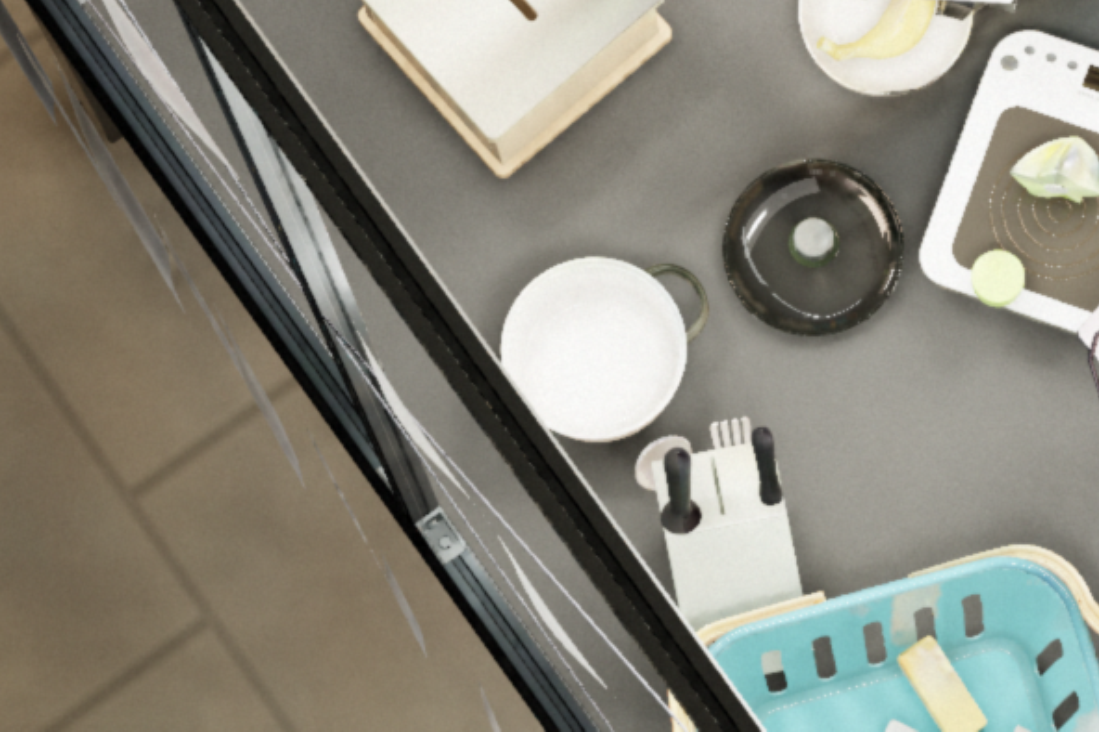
At what distance from the camera does the white pot near (574, 344) appear?
a: 1.7 m b: 3.7 m c: 17.7 m d: 8.1 m

b

Grasp planning: width of the black pot lid, in m? Roughly is fine.

0.1 m

Estimate the distance between the camera and the black pot lid.
a: 3.7 m b: 1.8 m

a

At what distance from the camera does the wooden box appear?
a: 3.8 m b: 1.8 m

a

How far into the scene is the toy cheese, counting from the camera?
a: 2.2 m b: 3.6 m

b

